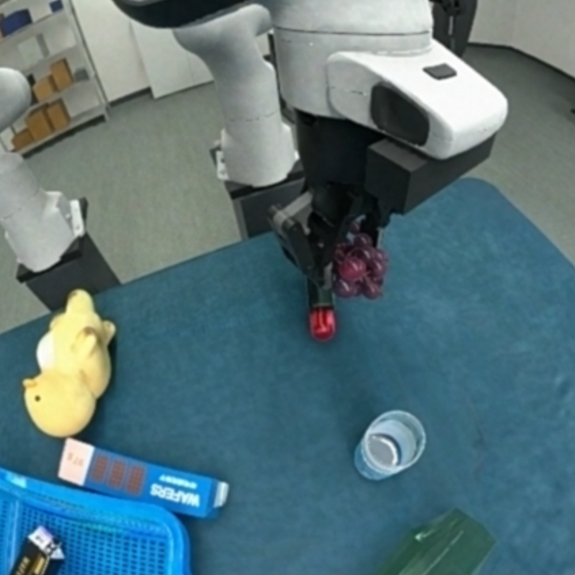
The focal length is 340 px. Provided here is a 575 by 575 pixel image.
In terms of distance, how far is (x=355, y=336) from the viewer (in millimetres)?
457

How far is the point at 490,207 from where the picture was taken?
60.1cm

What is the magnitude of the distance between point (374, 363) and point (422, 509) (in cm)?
19.7

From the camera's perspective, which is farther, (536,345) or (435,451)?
(536,345)

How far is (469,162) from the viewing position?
0.16 meters

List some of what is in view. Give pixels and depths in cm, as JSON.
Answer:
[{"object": "grapes", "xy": [375, 261], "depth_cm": 27.9}, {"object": "clear plastic jar", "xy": [378, 461], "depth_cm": 26.2}, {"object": "yellow plush toy", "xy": [80, 355], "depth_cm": 35.9}, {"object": "green spray bottle", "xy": [456, 552], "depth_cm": 22.2}, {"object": "blue basket", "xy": [136, 518], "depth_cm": 24.0}, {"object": "blue wafer box", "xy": [118, 484], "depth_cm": 30.4}]

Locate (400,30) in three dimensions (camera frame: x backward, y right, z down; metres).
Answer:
(-0.117, 0.052, -0.115)

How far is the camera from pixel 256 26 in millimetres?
427

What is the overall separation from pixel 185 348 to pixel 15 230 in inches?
16.76

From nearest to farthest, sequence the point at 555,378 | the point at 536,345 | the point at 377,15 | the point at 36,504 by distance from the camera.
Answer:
1. the point at 377,15
2. the point at 36,504
3. the point at 555,378
4. the point at 536,345

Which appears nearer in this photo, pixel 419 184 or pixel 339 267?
pixel 419 184

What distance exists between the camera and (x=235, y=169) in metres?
0.65

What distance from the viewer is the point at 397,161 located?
0.13 metres

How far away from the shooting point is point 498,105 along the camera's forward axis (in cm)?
12.6

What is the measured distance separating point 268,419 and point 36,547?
0.35m

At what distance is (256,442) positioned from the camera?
0.38 metres

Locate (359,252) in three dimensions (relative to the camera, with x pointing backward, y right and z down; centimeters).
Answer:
(-28.3, 6.1, -3.0)

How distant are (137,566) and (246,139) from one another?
2.245ft
